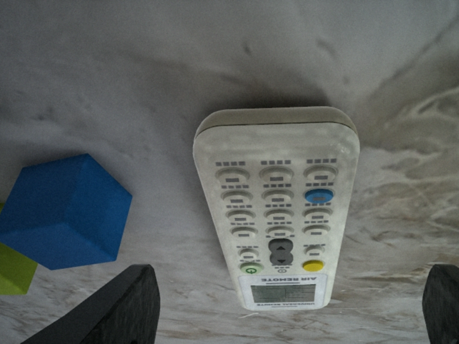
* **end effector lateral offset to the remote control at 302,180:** 0.3 cm right
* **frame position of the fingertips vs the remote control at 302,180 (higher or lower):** lower
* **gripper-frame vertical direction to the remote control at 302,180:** up
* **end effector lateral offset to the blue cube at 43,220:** 7.9 cm left
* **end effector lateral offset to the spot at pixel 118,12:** 4.4 cm left
